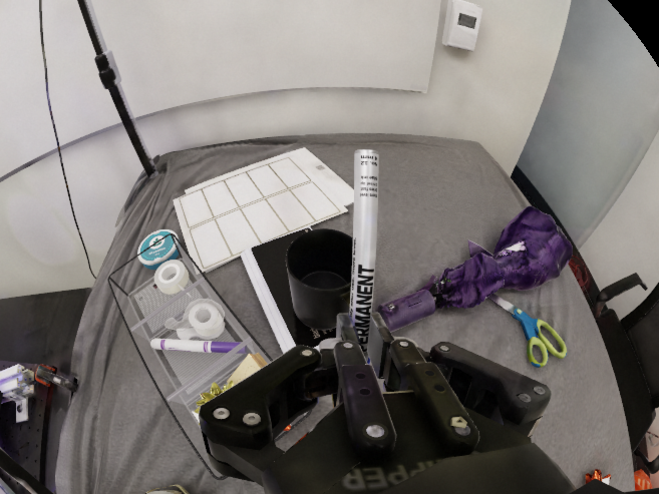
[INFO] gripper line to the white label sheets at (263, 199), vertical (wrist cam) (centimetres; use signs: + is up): 7.3
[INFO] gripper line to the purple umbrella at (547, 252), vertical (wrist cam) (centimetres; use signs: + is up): 2.5
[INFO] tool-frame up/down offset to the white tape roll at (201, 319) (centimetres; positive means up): -7.7
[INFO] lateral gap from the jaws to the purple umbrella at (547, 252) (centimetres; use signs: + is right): 36.4
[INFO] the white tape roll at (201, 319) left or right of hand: left
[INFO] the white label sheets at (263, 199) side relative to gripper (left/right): left
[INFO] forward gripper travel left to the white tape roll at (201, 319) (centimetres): 18.3
